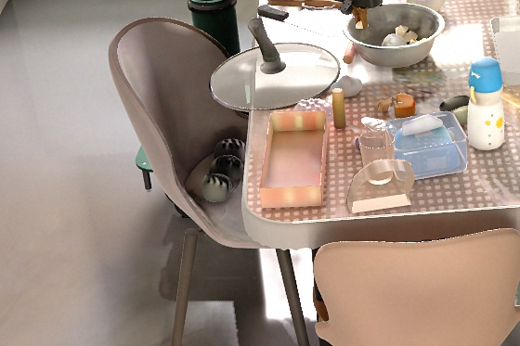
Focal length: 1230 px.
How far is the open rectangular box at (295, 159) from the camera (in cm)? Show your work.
Actual size ≈ 13.7 cm
Opposite edges: (263, 157), (325, 161)
Size in pixels = √((325 − 263)² + (161 − 157)²) = 62 px
Depth = focal length × actual size / size in pixels = 1230 × 13.7 / 62 = 271.8 cm
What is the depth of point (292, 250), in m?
3.624
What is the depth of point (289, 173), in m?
2.645
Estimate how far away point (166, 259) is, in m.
3.627
